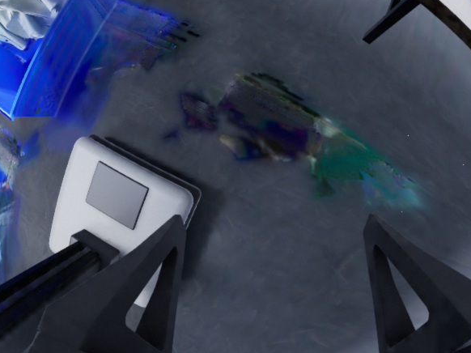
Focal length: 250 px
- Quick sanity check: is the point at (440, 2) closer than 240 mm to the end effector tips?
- No
